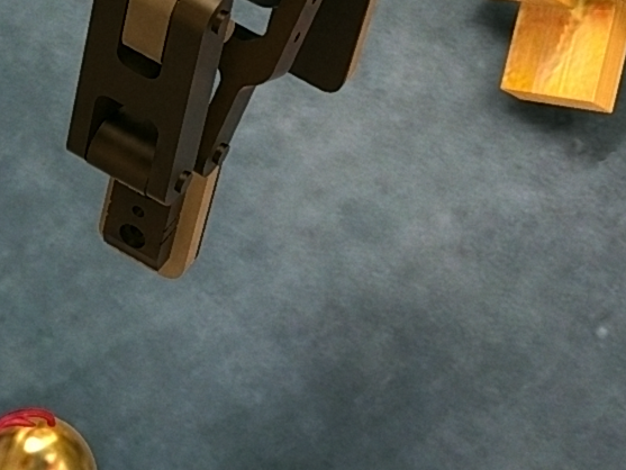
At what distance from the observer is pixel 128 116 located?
64.2 cm

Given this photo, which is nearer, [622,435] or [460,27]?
[622,435]

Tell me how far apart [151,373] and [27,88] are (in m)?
0.100

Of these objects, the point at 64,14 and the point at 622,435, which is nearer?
the point at 622,435

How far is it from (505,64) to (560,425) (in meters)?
0.129

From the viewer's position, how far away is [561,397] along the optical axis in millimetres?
793

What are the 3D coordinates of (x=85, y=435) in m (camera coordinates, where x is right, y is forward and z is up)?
(-0.055, 0.753, -0.049)

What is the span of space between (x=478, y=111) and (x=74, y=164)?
11.8 cm

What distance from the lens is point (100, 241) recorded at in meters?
0.796

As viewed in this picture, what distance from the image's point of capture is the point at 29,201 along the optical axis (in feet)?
2.626

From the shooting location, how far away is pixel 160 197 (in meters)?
0.635

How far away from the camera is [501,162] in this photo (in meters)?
0.846

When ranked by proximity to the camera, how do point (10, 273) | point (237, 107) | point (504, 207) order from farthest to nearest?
point (504, 207)
point (10, 273)
point (237, 107)

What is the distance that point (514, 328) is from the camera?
31.72 inches

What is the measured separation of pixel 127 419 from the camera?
2.489 feet

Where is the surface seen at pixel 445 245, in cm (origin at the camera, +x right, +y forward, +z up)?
(3.5, 82.1, -0.3)
